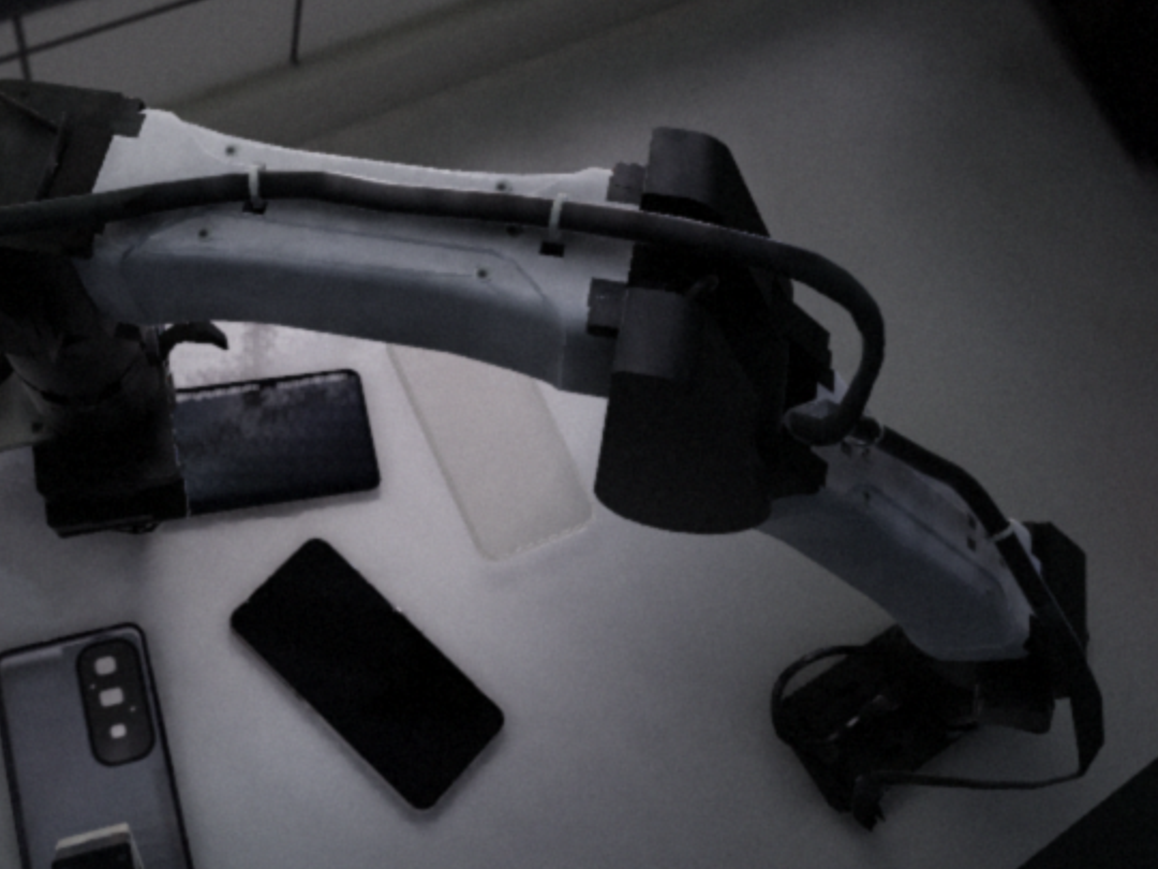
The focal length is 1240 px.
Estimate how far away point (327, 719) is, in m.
0.639
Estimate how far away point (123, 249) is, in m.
0.397
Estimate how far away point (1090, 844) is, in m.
1.597
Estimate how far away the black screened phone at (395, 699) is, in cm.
65.4
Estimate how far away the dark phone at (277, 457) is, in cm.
72.7
